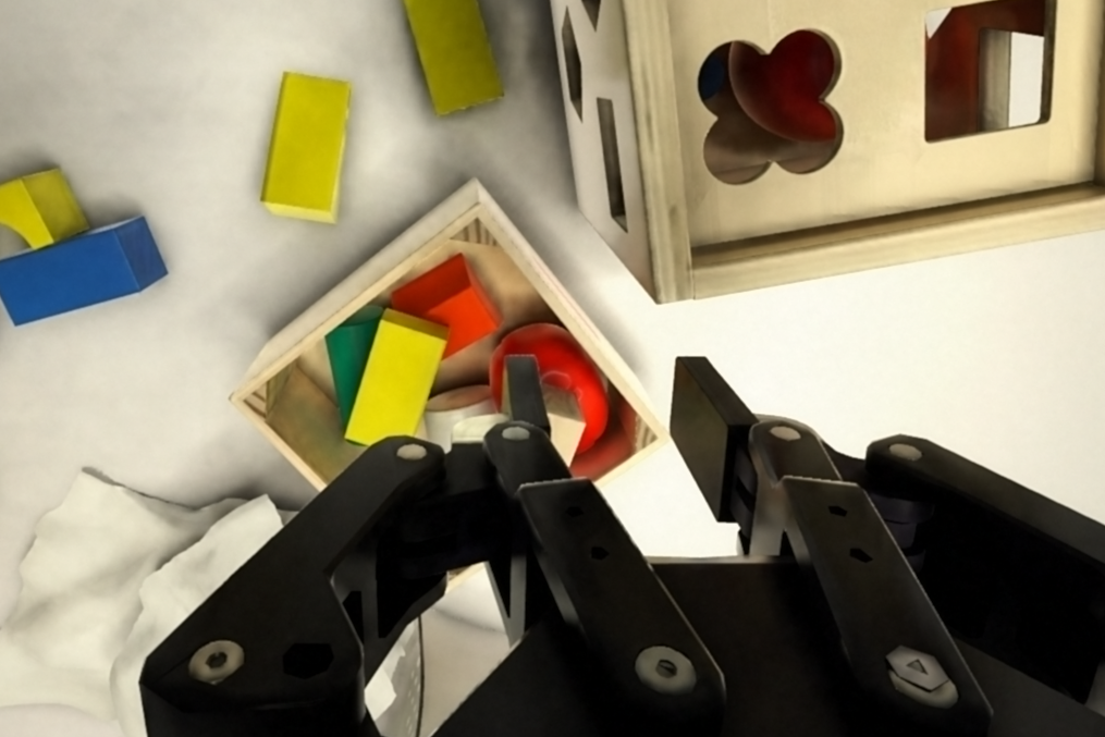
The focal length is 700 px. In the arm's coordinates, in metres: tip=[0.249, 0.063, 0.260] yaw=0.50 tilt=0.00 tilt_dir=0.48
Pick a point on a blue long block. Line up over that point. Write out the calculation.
Blue long block: pixel (106, 259)
Spot straight below the gripper: (537, 237)
Offset right in the image ≈ -0.189 m
Offset up in the image ≈ -0.004 m
Image right, in the arm's axes = (cos(yaw), sin(yaw)) = (cos(0.50), sin(0.50)) = (0.878, 0.479)
Image up, in the arm's axes = (-sin(yaw), cos(yaw)) = (-0.479, 0.878)
Move = offset right × image right + offset up × image up = -0.189 × (0.878, 0.479) + (-0.004) × (-0.479, 0.878) = (-0.164, -0.094) m
New position = tip + move = (0.249, 0.063) + (-0.164, -0.094) = (0.085, -0.031) m
Length of the move = √((-0.164)² + (-0.094)²) = 0.189 m
Already lined up (within 0.02 m)? 0.189 ≥ 0.02, so no
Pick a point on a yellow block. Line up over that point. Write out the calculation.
Yellow block: pixel (410, 370)
Spot straight below the gripper: (537, 237)
Offset right in the image ≈ -0.057 m
Offset up in the image ≈ -0.046 m
Image right, in the arm's axes = (cos(yaw), sin(yaw)) = (cos(0.50), sin(0.50)) = (0.878, 0.479)
Image up, in the arm's axes = (-sin(yaw), cos(yaw)) = (-0.479, 0.878)
Move = offset right × image right + offset up × image up = -0.057 × (0.878, 0.479) + (-0.046) × (-0.479, 0.878) = (-0.028, -0.068) m
New position = tip + move = (0.249, 0.063) + (-0.028, -0.068) = (0.221, -0.005) m
Length of the move = √((-0.028)² + (-0.068)²) = 0.074 m
Already lined up (within 0.02 m)? 0.074 ≥ 0.02, so no
